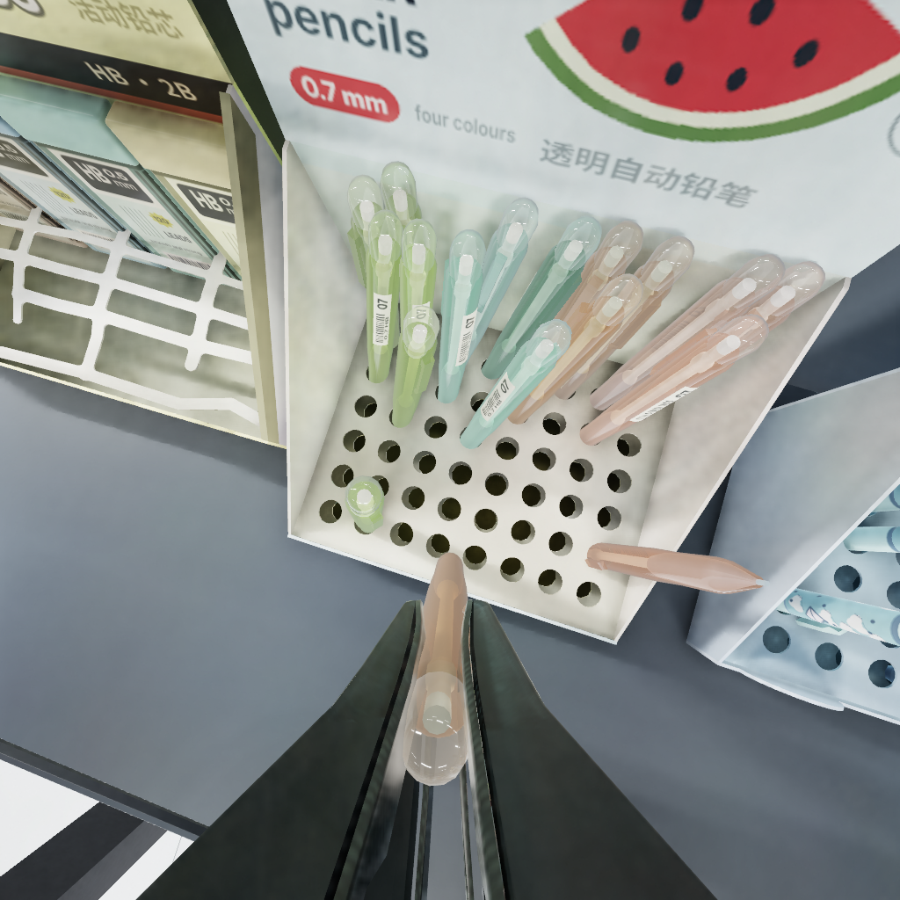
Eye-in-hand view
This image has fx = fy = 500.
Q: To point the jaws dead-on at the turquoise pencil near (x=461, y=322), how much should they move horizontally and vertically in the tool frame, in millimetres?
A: right 5 millimetres, then up 39 millimetres
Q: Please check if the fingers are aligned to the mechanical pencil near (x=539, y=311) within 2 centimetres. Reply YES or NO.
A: NO
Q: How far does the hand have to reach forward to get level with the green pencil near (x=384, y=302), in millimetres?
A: 101 millimetres
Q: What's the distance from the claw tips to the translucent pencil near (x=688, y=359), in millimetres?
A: 104 millimetres
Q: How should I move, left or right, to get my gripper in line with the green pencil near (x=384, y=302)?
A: left
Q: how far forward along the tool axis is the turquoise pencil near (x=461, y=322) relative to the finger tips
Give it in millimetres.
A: 94 millimetres
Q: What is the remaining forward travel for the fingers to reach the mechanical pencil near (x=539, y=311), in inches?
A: 3.9 inches
